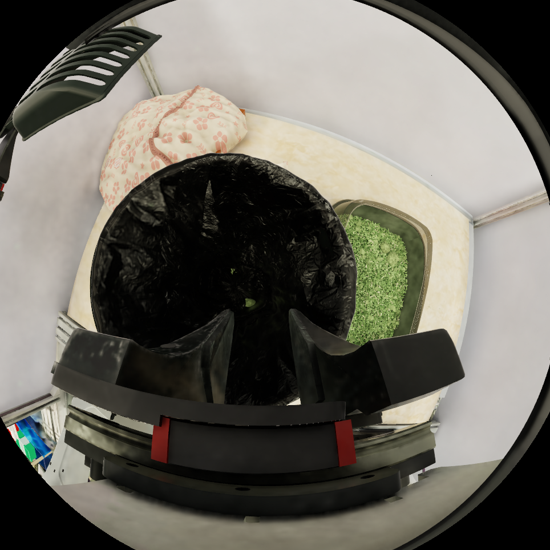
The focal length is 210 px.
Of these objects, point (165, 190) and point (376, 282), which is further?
point (376, 282)

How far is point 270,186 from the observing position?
19.2 centimetres

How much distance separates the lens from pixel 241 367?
0.694ft

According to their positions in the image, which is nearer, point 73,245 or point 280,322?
point 280,322

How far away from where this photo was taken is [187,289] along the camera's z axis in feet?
1.127

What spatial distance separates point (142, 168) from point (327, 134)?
0.490 meters

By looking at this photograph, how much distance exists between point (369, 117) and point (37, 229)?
2.814 feet

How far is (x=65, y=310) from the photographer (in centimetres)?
40.6

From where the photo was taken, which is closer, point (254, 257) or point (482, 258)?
point (254, 257)

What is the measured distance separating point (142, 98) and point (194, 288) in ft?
2.044

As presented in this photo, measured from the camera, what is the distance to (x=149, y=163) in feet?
1.175

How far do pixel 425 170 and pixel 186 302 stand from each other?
0.731 meters

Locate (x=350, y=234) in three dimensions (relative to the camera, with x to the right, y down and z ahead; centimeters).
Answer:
(17.0, -9.1, 45.1)

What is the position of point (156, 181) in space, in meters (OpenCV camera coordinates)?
(-0.112, -0.088, 0.165)

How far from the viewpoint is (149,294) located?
23.2 cm

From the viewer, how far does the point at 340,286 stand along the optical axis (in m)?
0.176

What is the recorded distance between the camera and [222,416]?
2.6 centimetres
